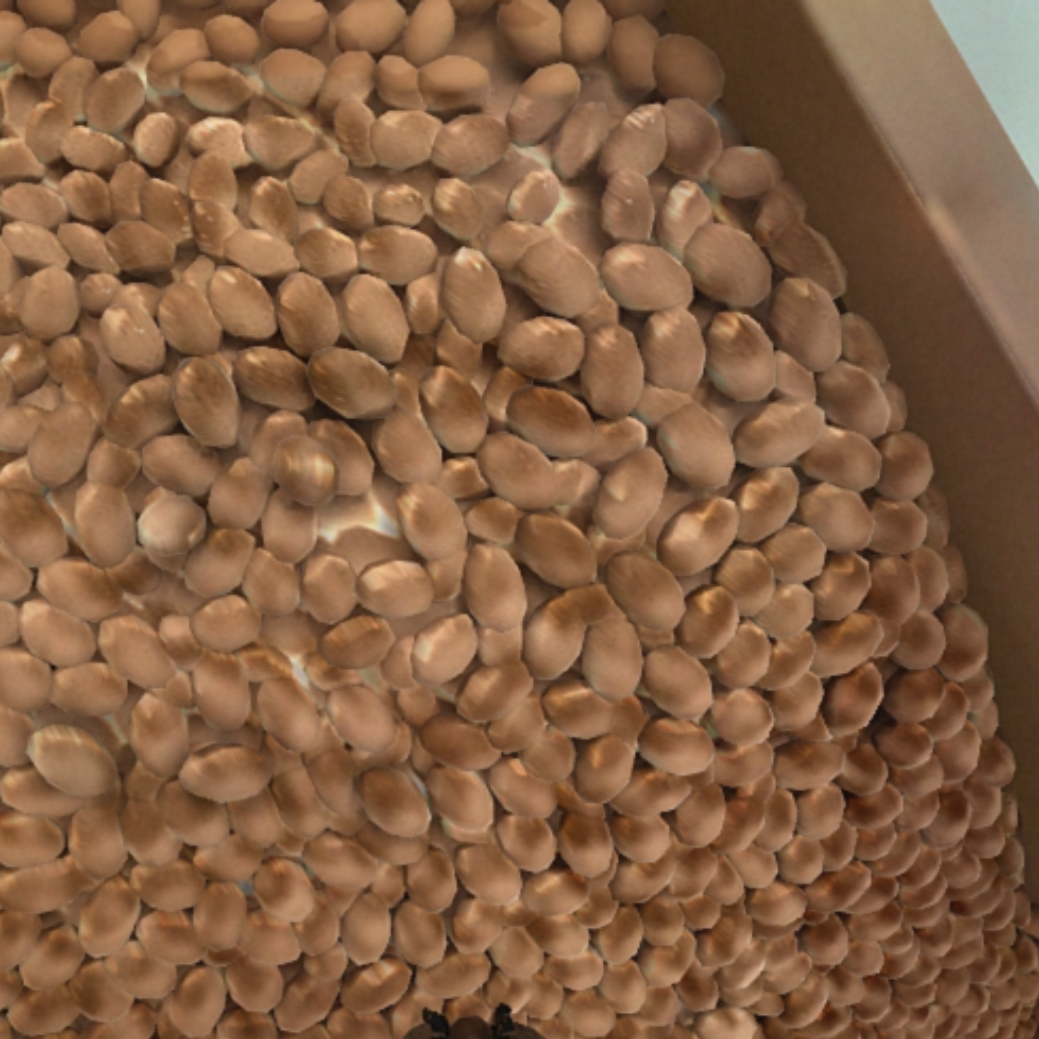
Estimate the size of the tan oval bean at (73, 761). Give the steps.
True size ≈ 1.6 cm
Edges: (48, 724), (95, 794)
Apparent size = √((95 − 48)² + (794 − 724)²) = 84 px
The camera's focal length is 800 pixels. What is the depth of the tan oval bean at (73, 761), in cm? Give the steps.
Depth = focal length × true size / apparent size = 800 × 1.6 / 84 = 15.2 cm
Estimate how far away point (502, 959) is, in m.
0.176
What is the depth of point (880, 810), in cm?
17.7
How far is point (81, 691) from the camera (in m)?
0.152
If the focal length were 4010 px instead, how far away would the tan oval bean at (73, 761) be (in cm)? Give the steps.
Depth = focal length × true size / apparent size = 4010 × 1.6 / 84 = 76.4 cm
